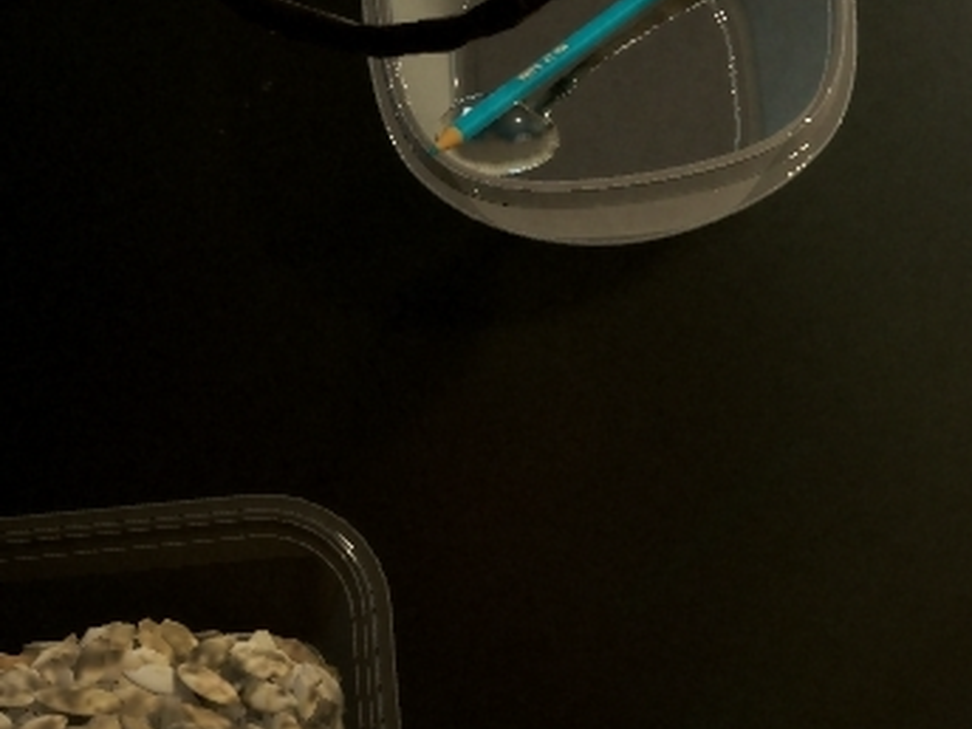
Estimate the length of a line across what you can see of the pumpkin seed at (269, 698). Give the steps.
True span ≈ 1.9 cm
Edge pixels: (237, 692), (296, 704)
Apparent span = √((296 - 237)² + (704 - 692)²) = 60 px
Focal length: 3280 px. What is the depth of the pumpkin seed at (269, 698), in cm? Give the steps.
Depth = focal length · true span / apparent span = 3280 · 1.9 / 60 = 103.9 cm
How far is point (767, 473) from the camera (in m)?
1.110
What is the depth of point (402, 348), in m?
1.120
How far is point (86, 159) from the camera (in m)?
1.141
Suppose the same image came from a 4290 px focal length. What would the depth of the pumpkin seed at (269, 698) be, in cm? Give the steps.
Depth = focal length · true span / apparent span = 4290 · 1.9 / 60 = 135.8 cm
